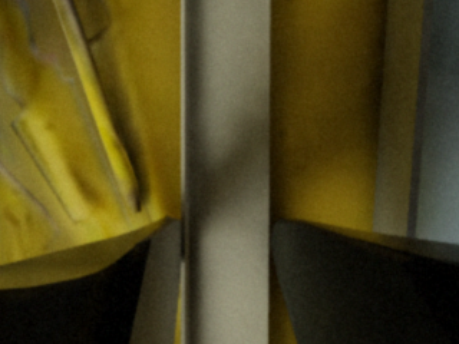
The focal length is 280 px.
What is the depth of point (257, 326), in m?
0.10
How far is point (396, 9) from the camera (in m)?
0.10
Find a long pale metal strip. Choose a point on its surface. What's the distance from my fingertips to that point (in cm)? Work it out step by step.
Where the fingertips would meet: at (226, 215), depth ≈ 9.0 cm
Long pale metal strip: at (214, 323), depth ≈ 10.0 cm
Ahead = object depth - fingertip depth = 10.0 - 9.0 = 1.0 cm
Right of the fingertips ≈ -0.3 cm
Down from the fingertips ≈ 4.1 cm
Distance = √(ahead² + right² + down²) = √(1.0² + (-0.3)² + 4.1²) = 4.2 cm
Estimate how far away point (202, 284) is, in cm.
10.0
